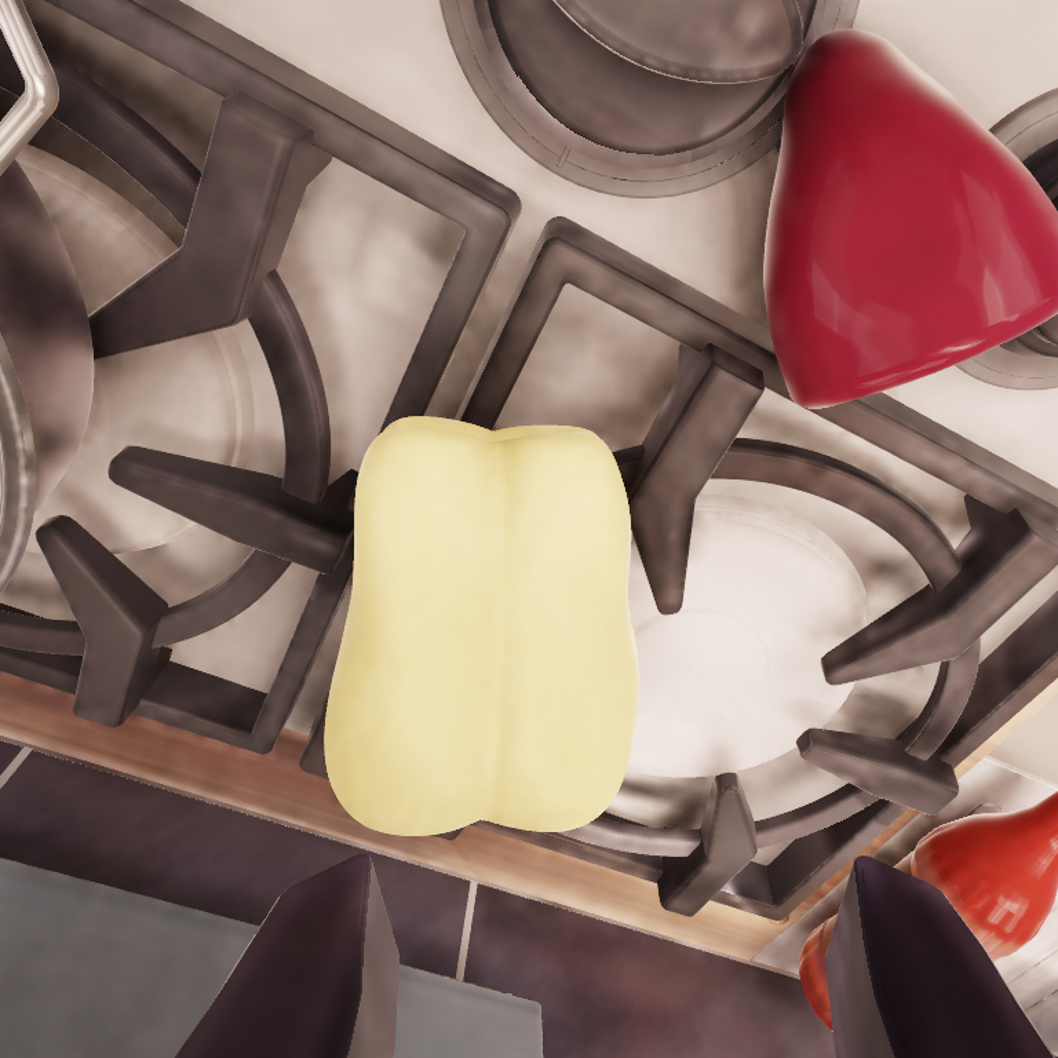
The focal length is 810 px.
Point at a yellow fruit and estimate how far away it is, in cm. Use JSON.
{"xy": [520, 551], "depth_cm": 10.1}
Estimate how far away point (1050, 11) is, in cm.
11.5
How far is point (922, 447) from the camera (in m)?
0.139
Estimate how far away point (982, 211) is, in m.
0.095
